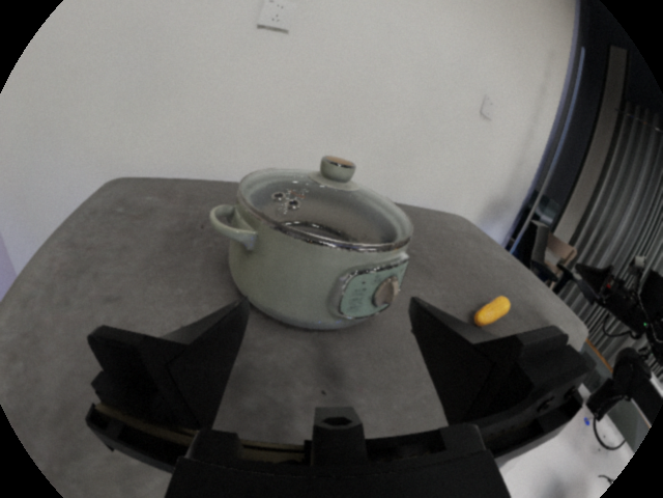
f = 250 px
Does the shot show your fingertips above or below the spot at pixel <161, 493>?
above
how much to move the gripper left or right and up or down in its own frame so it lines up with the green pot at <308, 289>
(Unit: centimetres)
left 2.0 cm; down 4.9 cm
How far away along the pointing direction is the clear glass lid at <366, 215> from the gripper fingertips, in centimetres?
15.2 cm
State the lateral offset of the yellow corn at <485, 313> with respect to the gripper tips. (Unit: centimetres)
right 27.9 cm
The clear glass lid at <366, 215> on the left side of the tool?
no
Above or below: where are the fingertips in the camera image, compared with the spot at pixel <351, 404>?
above
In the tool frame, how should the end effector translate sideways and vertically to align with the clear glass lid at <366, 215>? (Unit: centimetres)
right 4.2 cm; up 1.9 cm
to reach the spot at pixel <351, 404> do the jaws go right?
yes
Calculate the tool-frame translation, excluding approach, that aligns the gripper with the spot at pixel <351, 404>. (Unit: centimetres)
right 2.4 cm; down 15.9 cm
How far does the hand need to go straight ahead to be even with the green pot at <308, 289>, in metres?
0.111 m
